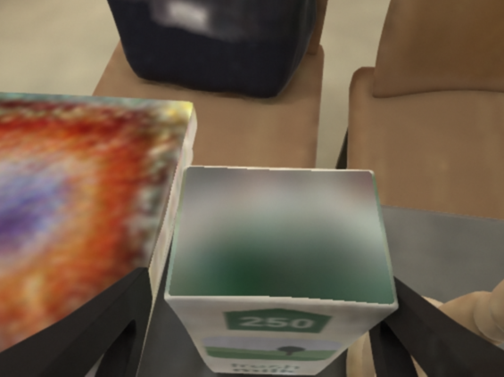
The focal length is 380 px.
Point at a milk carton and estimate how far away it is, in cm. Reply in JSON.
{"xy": [304, 300], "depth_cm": 8.5}
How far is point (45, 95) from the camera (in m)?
0.230
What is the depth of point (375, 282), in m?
0.087
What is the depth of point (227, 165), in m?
0.627
